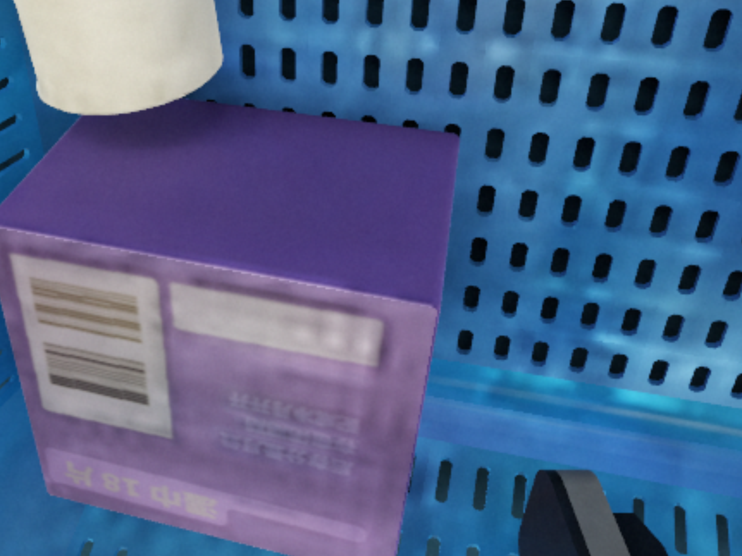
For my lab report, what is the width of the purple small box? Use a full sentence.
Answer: The real width of the purple small box is roughly 2.6 inches.
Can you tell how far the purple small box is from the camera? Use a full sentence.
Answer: The camera's distance to the purple small box comes out to 5.0 inches.
